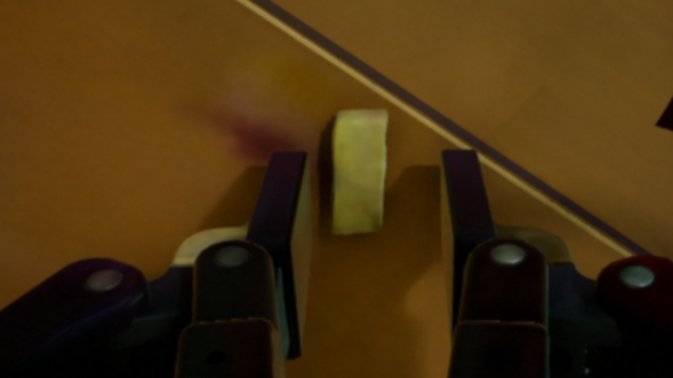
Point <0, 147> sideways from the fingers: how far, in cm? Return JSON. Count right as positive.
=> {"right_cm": -7.4}
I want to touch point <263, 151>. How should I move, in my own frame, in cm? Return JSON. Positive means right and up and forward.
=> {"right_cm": -2.2, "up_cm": 0.5, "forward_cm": 0.8}
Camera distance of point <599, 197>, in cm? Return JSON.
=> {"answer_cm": 20.3}
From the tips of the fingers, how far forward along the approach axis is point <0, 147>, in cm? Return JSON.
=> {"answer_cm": 0.6}
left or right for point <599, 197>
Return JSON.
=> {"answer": "right"}
